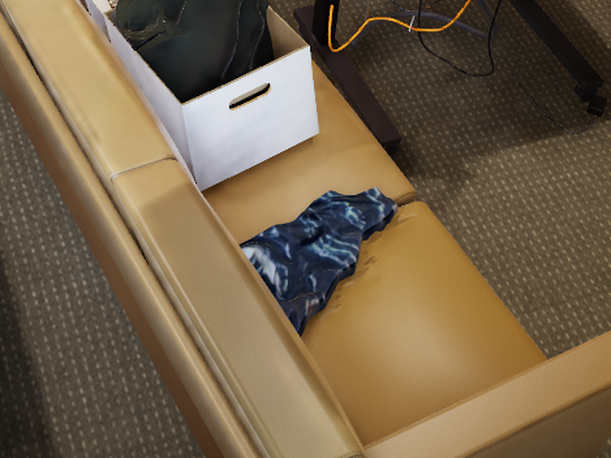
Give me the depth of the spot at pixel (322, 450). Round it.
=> 1.7 m
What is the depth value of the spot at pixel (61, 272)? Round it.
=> 2.9 m
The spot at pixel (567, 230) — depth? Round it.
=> 3.1 m
